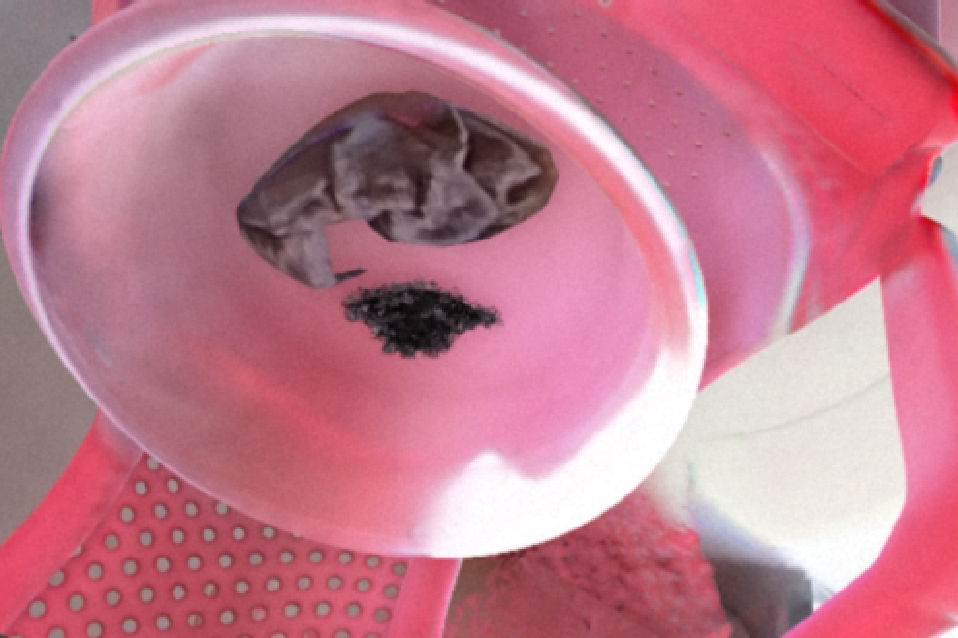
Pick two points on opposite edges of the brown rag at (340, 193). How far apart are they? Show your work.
Actual size ≈ 16.5 cm
Edge pixels: (238, 226), (529, 135)
Apparent size = sqrt((529 - 238)^2 + (226 - 135)^2) = 305 px
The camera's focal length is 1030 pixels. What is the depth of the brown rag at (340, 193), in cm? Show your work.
Distance from the camera = focal length * actual size / apparent size = 1030 * 16.5 / 305 = 55.7 cm
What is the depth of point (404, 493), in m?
0.617
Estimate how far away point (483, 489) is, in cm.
60.7
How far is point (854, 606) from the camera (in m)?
0.443
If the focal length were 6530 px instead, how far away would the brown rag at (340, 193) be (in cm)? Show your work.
Distance from the camera = focal length * actual size / apparent size = 6530 * 16.5 / 305 = 353.3 cm
